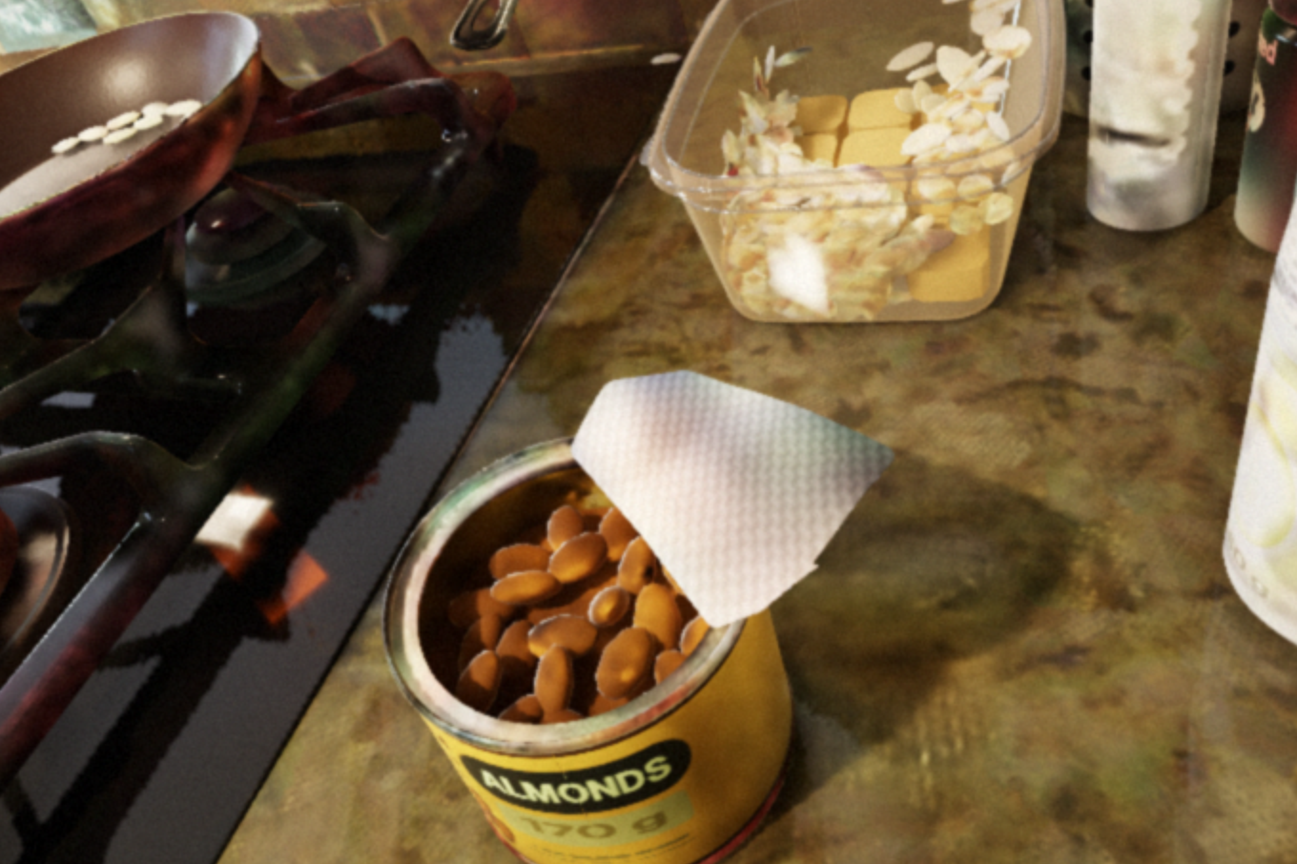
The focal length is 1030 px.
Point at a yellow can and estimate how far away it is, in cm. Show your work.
Location: (687, 447)
Endpoints: (524, 862), (691, 371)
Size in pixels = sqrt((691 - 524)^2 + (862 - 371)^2) = 519 px
Real size: about 11.7 cm
Distance = focal length * real size / size in pixels = 1030 * 11.7 / 519 = 23.2 cm
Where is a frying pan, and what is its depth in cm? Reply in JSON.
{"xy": [31, 226], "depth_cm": 37.9}
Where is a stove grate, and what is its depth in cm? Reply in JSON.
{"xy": [346, 96], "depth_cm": 56.3}
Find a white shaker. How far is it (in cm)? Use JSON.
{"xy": [1135, 96], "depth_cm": 32.4}
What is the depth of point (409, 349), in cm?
41.2
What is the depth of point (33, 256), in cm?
39.5
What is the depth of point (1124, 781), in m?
0.221
